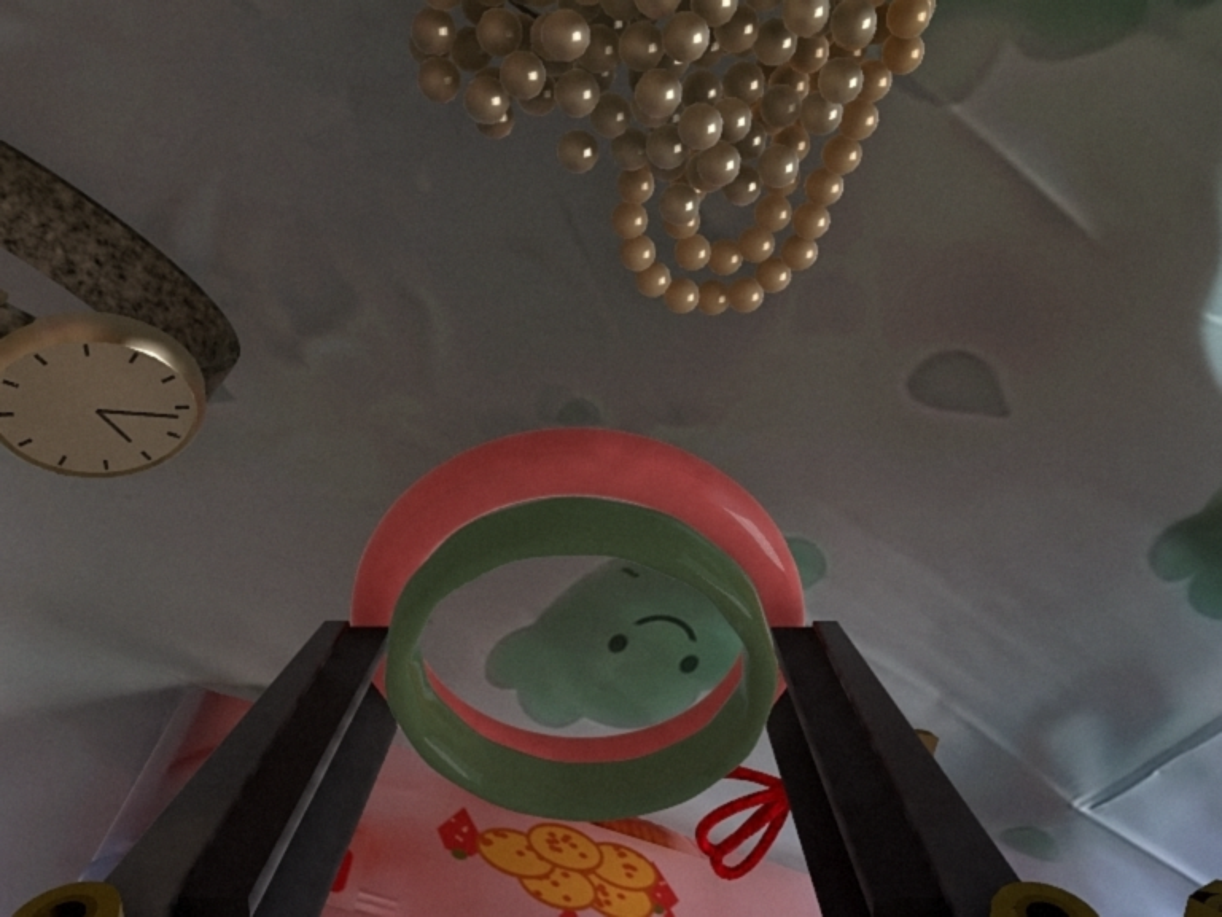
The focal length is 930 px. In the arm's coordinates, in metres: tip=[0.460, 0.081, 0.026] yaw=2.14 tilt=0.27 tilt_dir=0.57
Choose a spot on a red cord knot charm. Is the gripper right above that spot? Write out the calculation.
Red cord knot charm: pixel (778, 807)
Where the gripper would land: (584, 604)
Offset right in the picture ≈ 0.041 m
Offset up in the picture ≈ -0.042 m
Picture right, in the arm's axes = (cos(yaw), sin(yaw)) = (cos(2.14), sin(2.14)) = (-0.539, 0.842)
Picture up, in the arm's axes = (-sin(yaw), cos(yaw)) = (-0.842, -0.539)
Move = offset right × picture right + offset up × picture up = 0.041 × (-0.539, 0.842) + (-0.042) × (-0.842, -0.539) = (0.013, 0.057) m
Target = tip + move = (0.460, 0.081) + (0.013, 0.057) = (0.473, 0.138) m
Length of the move = √(0.013² + 0.057²) = 0.058 m
Lined up (within 0.02 m)? 0.058 ≥ 0.02, so no
